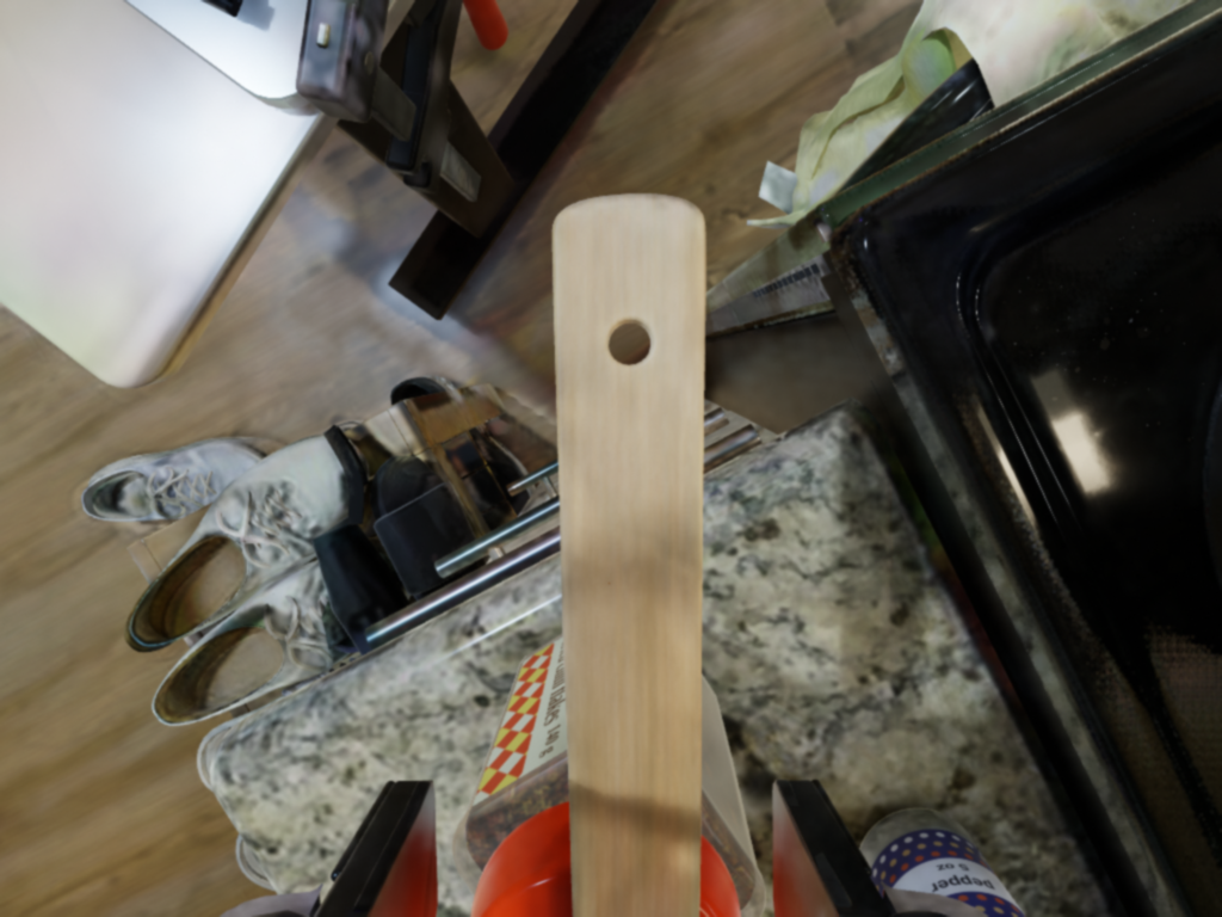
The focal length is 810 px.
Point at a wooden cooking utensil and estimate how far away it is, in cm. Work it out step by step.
Pixel: (646, 486)
Endpoints: (560, 555), (702, 555)
Size in the image = 702 - 560 = 142 px
Actual size ≈ 2.4 cm
Depth = focal length * actual size / size in the image = 810 * 2.4 / 142 = 13.7 cm
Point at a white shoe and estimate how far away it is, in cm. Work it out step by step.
Pixel: (289, 640)
Endpoints: (225, 618), (268, 693)
Size in the image = sqrt((268 - 225)^2 + (693 - 618)^2) = 86 px
Actual size ≈ 6.9 cm
Depth = focal length * actual size / size in the image = 810 * 6.9 / 86 = 65.0 cm
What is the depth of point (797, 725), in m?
0.30
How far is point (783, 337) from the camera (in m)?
0.39
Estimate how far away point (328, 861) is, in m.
0.31
